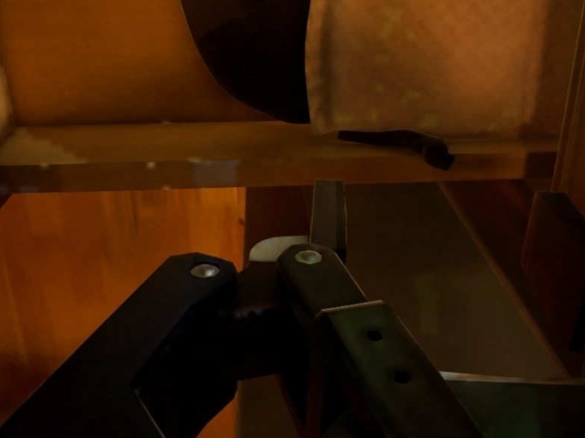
### In this picture, how far from the camera is pixel column 324, row 107, in centimeters?
38.9

### Would you say pixel column 466, row 56 or pixel column 578, row 434 is farther from the camera?
pixel column 466, row 56

### what is distance of pixel column 490, row 427 to the camera
In centimeters, please.
8.7

### how far is pixel column 502, row 409 from pixel column 466, row 56 in real life
In centimeters, please.
32.2

### Give the depth of pixel column 502, row 409 relative to the camera. In centimeters, please.
9.1

### What's the camera depth reading for pixel column 66, row 142, in centimeters?
40.4

